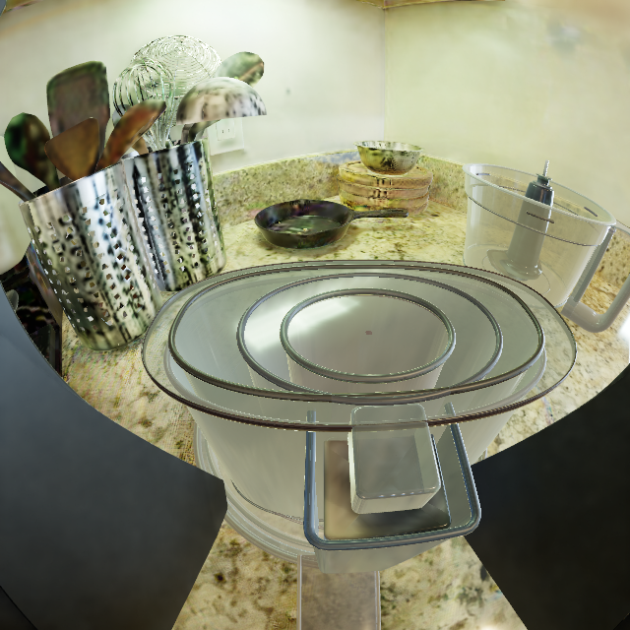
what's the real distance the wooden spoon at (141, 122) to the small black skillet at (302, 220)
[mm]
339
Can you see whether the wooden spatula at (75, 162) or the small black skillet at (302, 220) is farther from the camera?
small black skillet
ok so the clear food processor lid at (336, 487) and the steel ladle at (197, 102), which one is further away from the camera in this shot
steel ladle
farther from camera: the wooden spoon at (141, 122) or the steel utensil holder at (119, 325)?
steel utensil holder
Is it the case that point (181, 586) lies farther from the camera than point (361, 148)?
no
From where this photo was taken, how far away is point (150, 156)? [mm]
259
